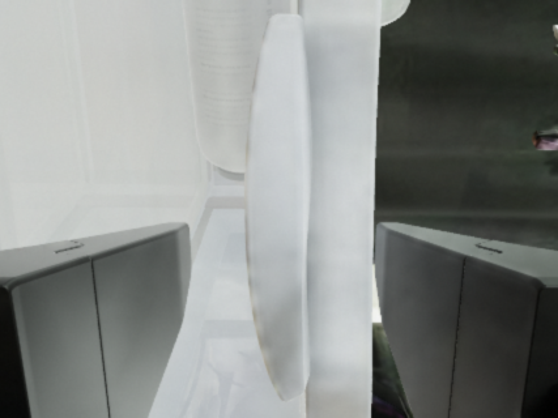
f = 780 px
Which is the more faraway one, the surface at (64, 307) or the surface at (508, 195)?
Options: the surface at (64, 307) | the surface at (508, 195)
the surface at (508, 195)
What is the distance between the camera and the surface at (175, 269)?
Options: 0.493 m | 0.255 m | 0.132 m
0.132 m
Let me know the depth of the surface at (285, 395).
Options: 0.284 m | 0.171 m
0.171 m
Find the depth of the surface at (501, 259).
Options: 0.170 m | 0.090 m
0.090 m
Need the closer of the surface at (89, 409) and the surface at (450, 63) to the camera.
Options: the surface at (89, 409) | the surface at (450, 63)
the surface at (89, 409)
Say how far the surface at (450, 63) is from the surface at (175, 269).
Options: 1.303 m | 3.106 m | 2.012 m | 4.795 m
1.303 m
